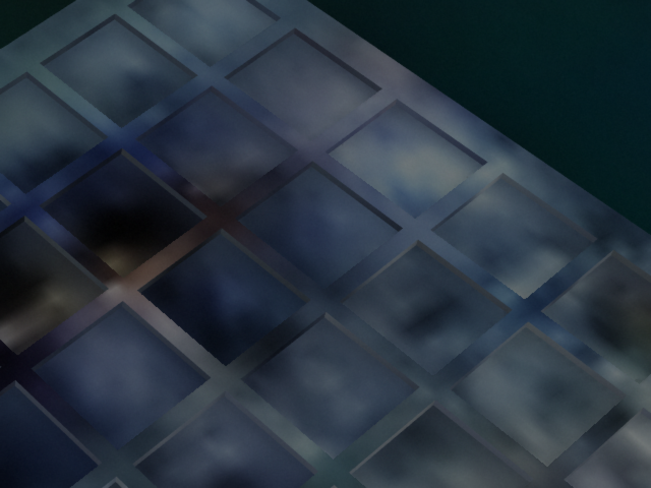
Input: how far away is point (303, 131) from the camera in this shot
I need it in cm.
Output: 66.4 cm
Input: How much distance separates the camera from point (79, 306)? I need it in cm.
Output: 60.1 cm
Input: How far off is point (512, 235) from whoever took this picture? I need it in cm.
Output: 65.0 cm
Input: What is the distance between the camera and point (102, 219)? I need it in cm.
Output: 62.5 cm
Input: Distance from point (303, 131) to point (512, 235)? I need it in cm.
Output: 8.1 cm
